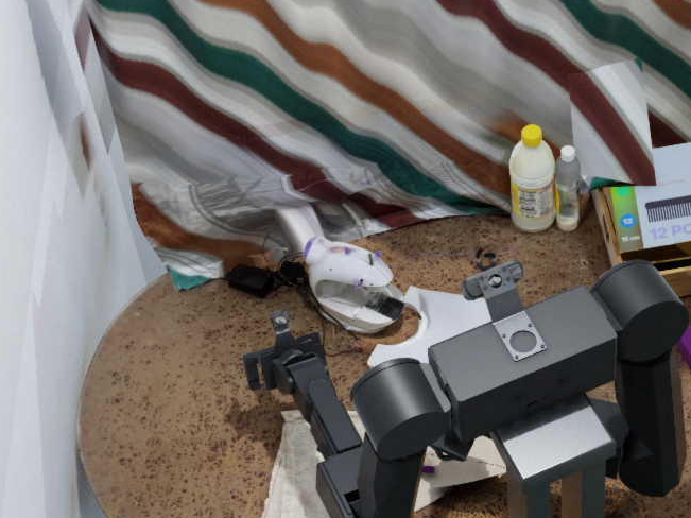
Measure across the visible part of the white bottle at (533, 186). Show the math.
Real size ≈ 8.3 cm
Endpoints: (510, 186), (554, 186)
Size in pixels = 554 − 510 = 44 px
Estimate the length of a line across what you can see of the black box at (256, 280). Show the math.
Real size ≈ 9.1 cm
Endpoints: (228, 271), (272, 286)
Size in pixels = √((272 − 228)² + (286 − 271)²) = 46 px
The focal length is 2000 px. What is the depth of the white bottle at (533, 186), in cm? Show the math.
Depth = focal length × real size / size in pixels = 2000 × 8.3 / 44 = 377.3 cm
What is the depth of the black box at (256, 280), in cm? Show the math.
Depth = focal length × real size / size in pixels = 2000 × 9.1 / 46 = 395.7 cm
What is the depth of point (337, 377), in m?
3.74
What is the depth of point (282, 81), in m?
3.62
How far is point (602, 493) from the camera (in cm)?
311.3
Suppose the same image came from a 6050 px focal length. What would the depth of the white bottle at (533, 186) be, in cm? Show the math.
Depth = focal length × real size / size in pixels = 6050 × 8.3 / 44 = 1141.3 cm
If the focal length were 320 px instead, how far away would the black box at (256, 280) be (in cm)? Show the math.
Depth = focal length × real size / size in pixels = 320 × 9.1 / 46 = 63.3 cm
